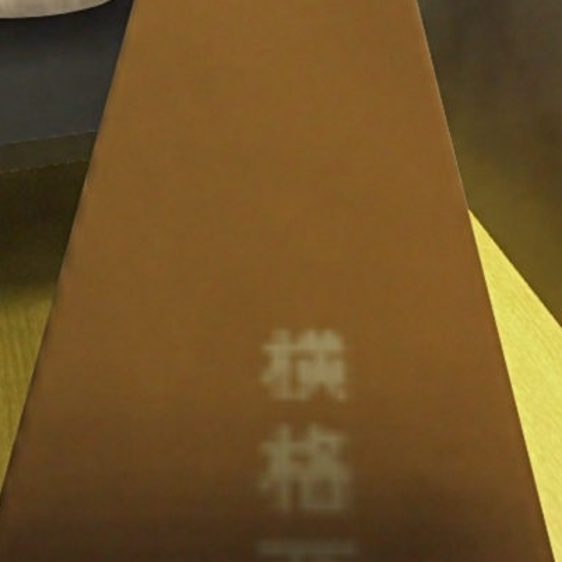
distance from point x=122, y=112 to point x=213, y=350 in centimeters? Roughly is fine. Reply in plain English. -> I'd say 4 cm.
If I'm looking through this camera, how far away is point x=122, y=112 in centimeters? Roughly is fine. Reply in plain English. -> The camera is 9 cm from point x=122, y=112.
Can you tell how far point x=4, y=4 is from the camera in centimeters? Roughly is fine. Reply in plain English. -> It's about 35 cm away.
